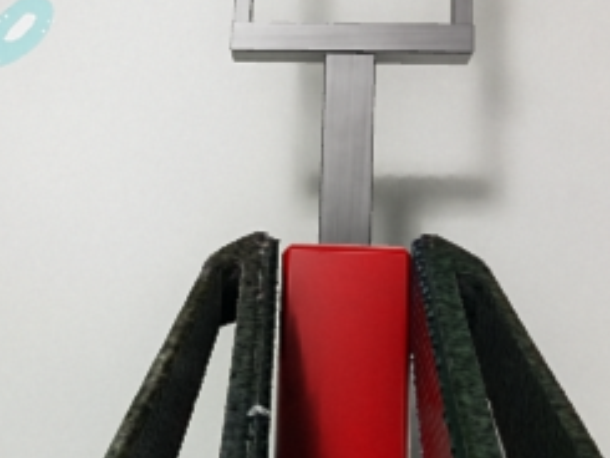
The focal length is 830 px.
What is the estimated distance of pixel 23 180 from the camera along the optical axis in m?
0.167

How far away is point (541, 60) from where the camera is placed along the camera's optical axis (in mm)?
171

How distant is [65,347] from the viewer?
16.0cm

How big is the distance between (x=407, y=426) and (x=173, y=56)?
97 millimetres

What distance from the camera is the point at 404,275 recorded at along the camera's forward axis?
0.373 ft

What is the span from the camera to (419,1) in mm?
174

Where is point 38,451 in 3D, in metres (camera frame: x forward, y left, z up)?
(0.155, 0.051, -0.043)

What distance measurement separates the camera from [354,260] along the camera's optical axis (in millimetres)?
114

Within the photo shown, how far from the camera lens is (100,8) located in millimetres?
175

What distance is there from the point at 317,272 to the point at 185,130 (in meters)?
0.067

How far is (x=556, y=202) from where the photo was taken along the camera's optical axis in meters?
0.164

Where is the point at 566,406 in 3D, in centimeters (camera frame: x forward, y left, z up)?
(8.7, -2.7, -1.8)

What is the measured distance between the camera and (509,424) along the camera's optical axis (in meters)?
0.101

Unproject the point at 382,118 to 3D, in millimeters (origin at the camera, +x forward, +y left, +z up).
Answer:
(169, -15, 22)

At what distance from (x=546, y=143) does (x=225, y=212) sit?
64 mm
